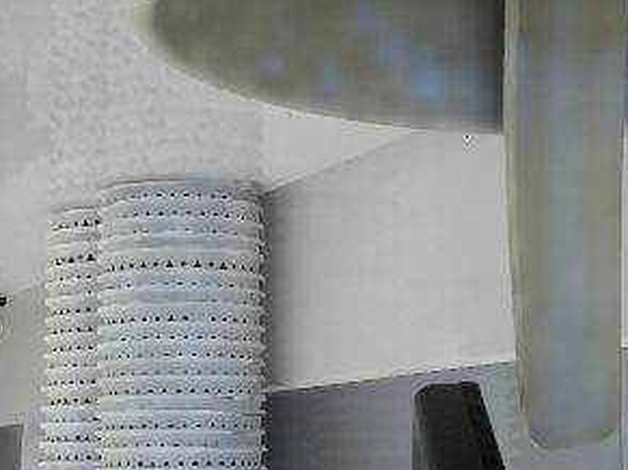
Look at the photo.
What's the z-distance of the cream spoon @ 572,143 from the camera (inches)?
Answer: Roughly 6.7 in from the viewpoint.
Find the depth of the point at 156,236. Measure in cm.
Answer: The point at 156,236 sits about 83.6 cm away.
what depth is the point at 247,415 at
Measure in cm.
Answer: Looks like 84.2 cm.
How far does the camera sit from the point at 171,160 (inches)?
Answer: Roughly 31.4 in from the viewpoint.
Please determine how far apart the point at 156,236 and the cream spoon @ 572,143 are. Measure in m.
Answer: approx 0.675 m
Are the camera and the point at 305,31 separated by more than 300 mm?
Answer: No
